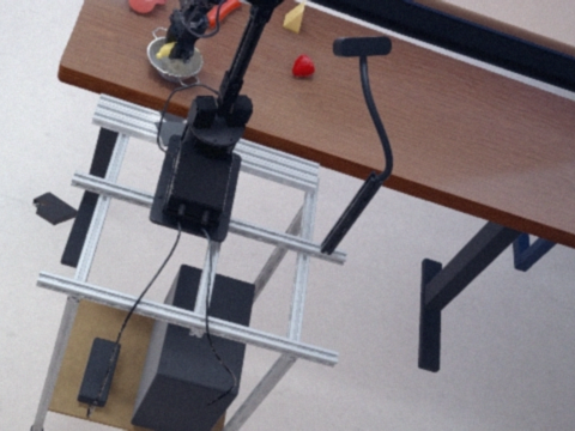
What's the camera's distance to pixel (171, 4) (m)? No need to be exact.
approximately 1.7 m

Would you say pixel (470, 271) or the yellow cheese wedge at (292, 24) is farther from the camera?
pixel (470, 271)

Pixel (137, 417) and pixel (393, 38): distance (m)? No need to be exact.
approximately 1.0 m

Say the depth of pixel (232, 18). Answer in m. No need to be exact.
approximately 1.7 m

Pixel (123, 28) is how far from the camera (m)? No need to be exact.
approximately 1.6 m

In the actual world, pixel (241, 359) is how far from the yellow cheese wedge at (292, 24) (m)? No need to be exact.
approximately 0.7 m

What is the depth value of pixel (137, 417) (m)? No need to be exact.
approximately 1.7 m

